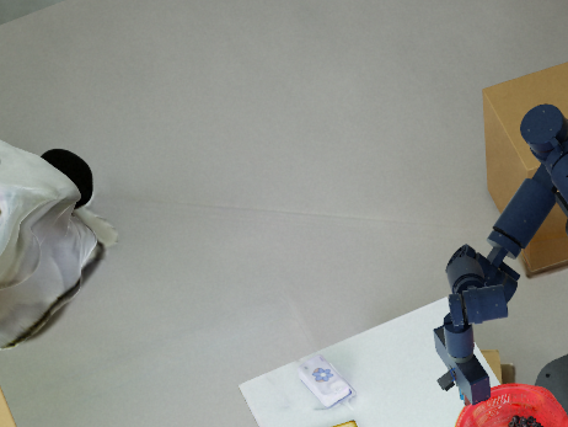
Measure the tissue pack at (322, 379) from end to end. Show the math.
Actual span ≈ 11.5 cm
Edge pixels: (306, 361), (341, 401)
Apparent span = √((341 - 306)² + (401 - 361)²) = 53 px
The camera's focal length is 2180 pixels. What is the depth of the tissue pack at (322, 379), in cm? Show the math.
Distance from the camera = focal length × actual span / apparent span = 2180 × 11.5 / 53 = 473.0 cm
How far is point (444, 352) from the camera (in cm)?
438.9
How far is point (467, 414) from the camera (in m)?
4.568
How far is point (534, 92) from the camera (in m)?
5.349
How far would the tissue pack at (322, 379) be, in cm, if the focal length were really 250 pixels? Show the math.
Distance from the camera = focal length × actual span / apparent span = 250 × 11.5 / 53 = 54.2 cm
